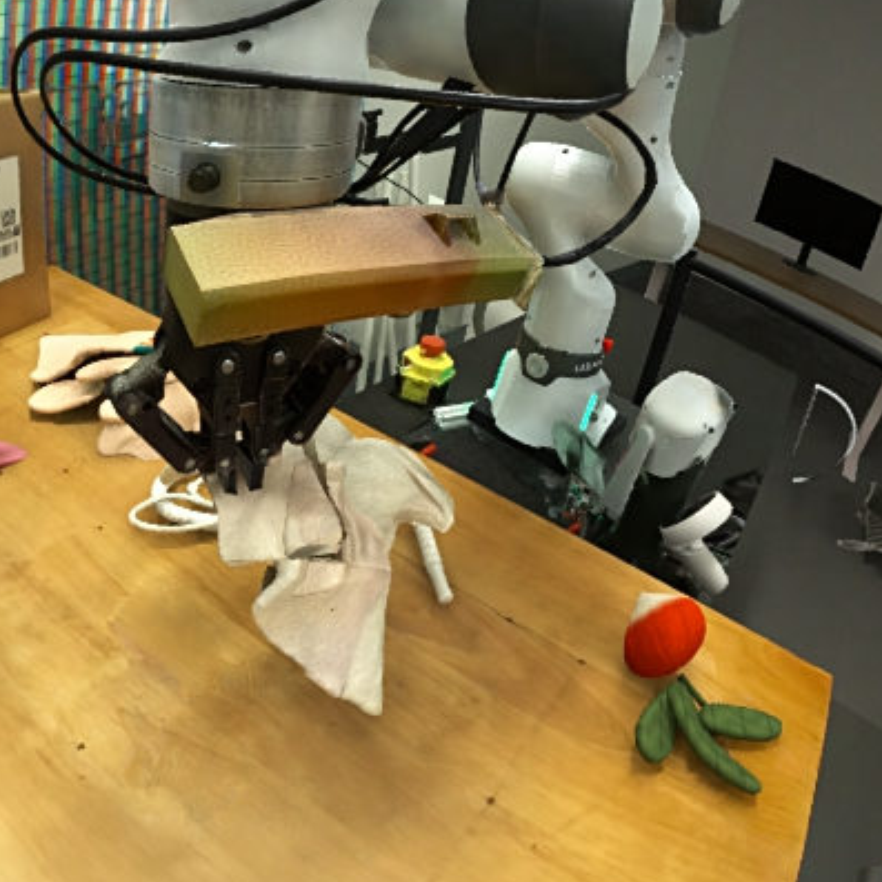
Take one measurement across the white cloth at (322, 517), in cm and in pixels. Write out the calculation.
Physical size ≈ 13.3 cm
Edge pixels: (274, 646), (354, 435)
Apparent size = sqrt((354 - 274)^2 + (646 - 435)^2) = 226 px
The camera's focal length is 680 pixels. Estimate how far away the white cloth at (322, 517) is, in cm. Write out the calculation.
Depth = focal length * physical size / apparent size = 680 * 13.3 / 226 = 40.0 cm
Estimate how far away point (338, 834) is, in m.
0.37
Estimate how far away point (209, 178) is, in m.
0.22
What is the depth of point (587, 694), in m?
0.49
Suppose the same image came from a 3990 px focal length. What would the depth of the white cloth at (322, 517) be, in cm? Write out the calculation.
Depth = focal length * physical size / apparent size = 3990 * 13.3 / 226 = 234.8 cm
